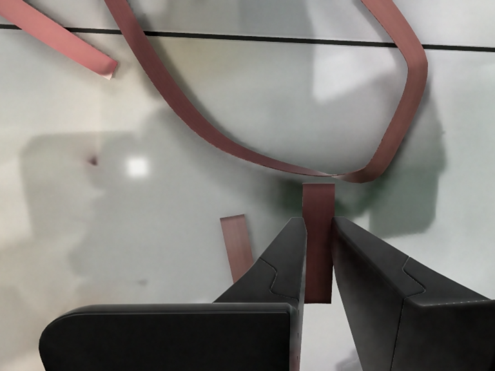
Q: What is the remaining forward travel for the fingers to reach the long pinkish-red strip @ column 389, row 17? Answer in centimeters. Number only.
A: 7.3
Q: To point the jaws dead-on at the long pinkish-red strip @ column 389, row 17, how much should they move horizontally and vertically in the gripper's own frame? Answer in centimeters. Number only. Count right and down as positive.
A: (4.1, -7.2)
